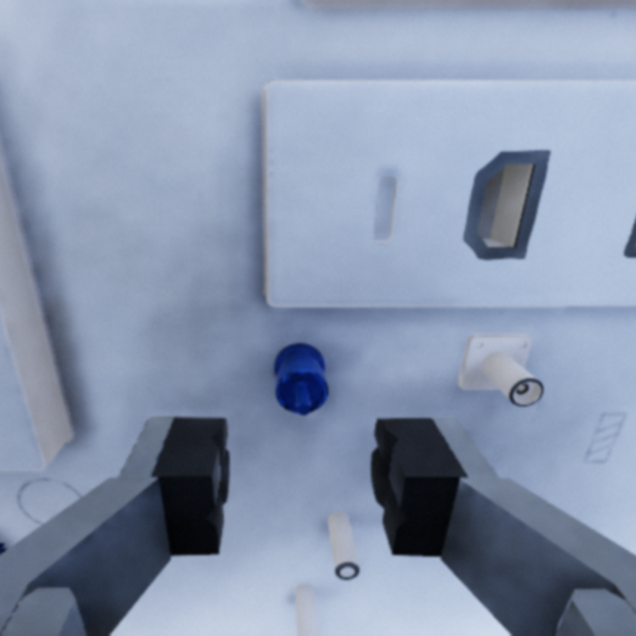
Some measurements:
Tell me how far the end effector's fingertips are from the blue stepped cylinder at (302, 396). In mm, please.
16 millimetres
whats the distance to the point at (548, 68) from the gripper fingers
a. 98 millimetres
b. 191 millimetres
a.
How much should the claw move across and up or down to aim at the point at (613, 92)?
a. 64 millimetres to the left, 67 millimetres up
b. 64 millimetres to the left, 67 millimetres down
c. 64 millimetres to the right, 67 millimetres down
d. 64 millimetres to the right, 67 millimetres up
d.
